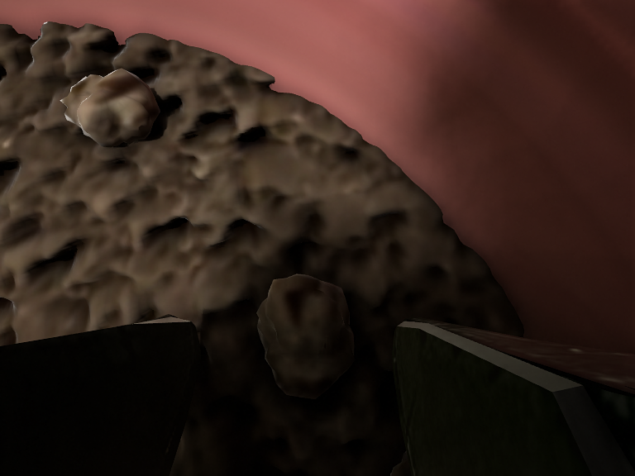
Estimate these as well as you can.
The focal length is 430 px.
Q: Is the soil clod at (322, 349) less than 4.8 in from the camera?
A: yes
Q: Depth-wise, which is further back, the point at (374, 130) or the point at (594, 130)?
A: the point at (374, 130)
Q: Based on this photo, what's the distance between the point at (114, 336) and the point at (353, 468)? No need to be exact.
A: 2 in
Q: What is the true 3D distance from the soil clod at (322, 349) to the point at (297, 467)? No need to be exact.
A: 1 in
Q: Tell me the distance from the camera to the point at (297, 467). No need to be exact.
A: 3 in
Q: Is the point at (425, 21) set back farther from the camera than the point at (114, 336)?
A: yes
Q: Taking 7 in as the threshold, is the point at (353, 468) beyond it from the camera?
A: no
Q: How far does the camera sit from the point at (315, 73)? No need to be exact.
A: 4 in
